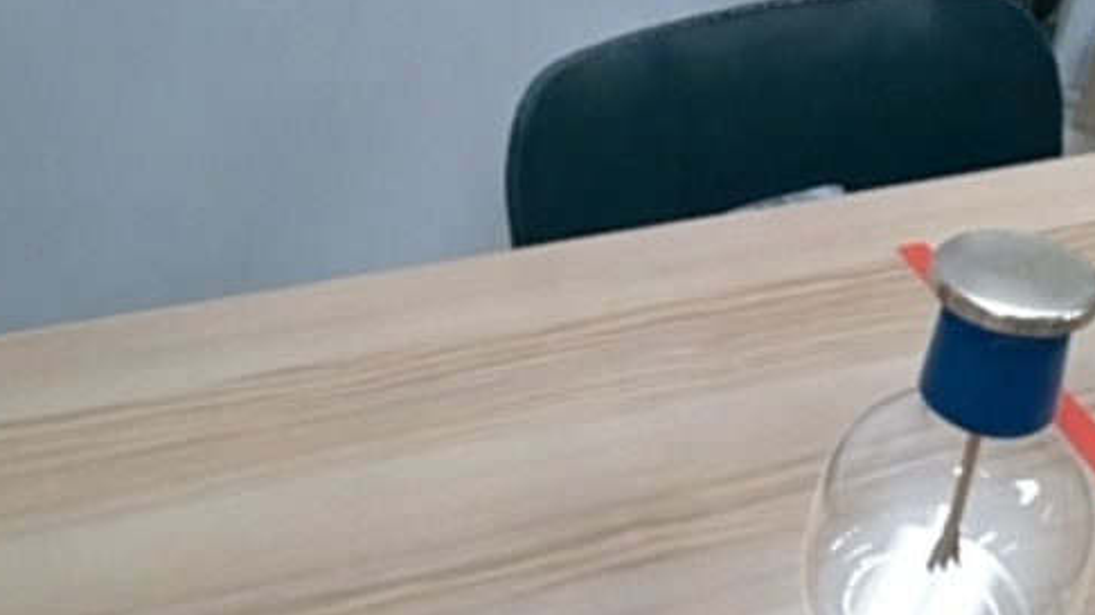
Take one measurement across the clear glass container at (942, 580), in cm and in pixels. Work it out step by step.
True size ≈ 8.9 cm
Edges: (809, 519), (1085, 593)
Apparent size = √((1085 - 809)² + (593 - 519)²) = 286 px
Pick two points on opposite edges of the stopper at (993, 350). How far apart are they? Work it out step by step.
True size ≈ 6.2 cm
Edges: (966, 432), (1032, 234)
Apparent size = √((1032 - 966)² + (432 - 234)²) = 209 px
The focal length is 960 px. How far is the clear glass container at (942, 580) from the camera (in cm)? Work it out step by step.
Depth = focal length × true size / apparent size = 960 × 8.9 / 286 = 29.9 cm
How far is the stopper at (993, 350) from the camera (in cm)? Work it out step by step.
Depth = focal length × true size / apparent size = 960 × 6.2 / 209 = 28.5 cm
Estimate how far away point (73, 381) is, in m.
0.47
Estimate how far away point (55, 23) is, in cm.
78.6
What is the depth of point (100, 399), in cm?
45.8
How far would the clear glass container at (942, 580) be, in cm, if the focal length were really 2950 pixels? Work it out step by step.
Depth = focal length × true size / apparent size = 2950 × 8.9 / 286 = 91.8 cm
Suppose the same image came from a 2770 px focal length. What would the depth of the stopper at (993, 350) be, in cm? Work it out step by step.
Depth = focal length × true size / apparent size = 2770 × 6.2 / 209 = 82.2 cm
